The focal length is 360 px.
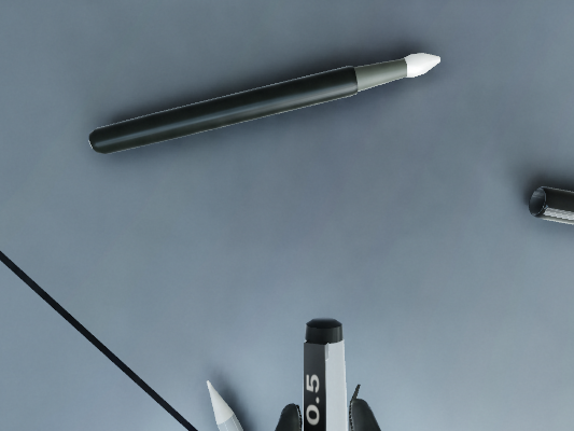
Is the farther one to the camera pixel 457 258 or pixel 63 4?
pixel 63 4

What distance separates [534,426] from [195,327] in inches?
5.21

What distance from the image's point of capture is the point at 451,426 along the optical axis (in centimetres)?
13.1

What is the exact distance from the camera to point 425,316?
133 mm

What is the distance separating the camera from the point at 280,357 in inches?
5.46

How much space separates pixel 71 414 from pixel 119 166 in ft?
0.324

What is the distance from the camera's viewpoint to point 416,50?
0.137m

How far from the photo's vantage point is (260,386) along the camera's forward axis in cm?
13.9

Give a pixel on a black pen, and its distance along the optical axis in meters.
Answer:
[285,101], 0.132 meters

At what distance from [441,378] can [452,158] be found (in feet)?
0.273

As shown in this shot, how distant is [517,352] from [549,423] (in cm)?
2.8

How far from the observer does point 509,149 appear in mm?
132

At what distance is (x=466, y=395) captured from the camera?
13.1cm

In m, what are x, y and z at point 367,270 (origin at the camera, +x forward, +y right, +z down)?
(0.136, 0.031, 0.021)

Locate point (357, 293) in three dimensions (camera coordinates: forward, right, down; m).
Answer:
(0.136, 0.027, 0.030)

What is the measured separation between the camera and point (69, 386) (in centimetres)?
14.7
